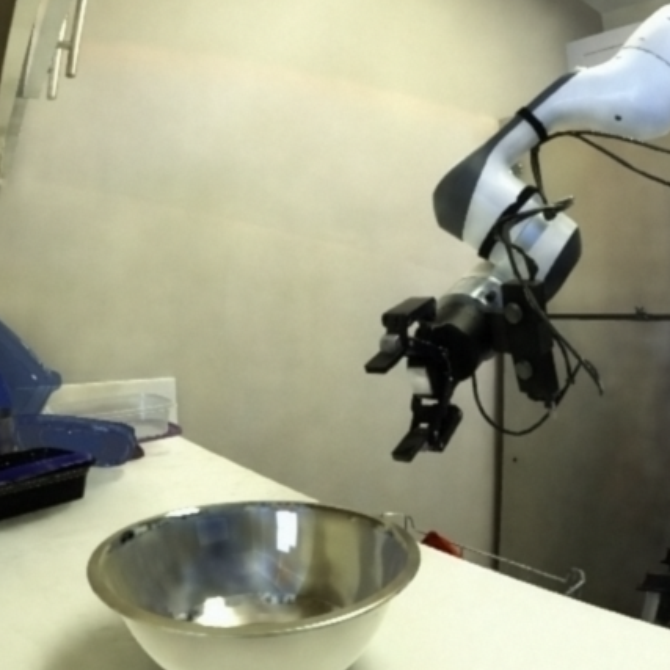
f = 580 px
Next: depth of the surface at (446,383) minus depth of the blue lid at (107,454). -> -0.235 m
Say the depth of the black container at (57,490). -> 0.621 m
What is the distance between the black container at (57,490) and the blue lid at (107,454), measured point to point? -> 0.169 m
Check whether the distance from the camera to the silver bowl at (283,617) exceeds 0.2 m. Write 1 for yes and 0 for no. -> 1
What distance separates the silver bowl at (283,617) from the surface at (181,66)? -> 1.041 m
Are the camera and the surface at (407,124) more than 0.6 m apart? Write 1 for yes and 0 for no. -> 1
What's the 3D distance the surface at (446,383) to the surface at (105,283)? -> 0.702 m
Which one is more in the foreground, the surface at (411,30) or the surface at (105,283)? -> the surface at (105,283)
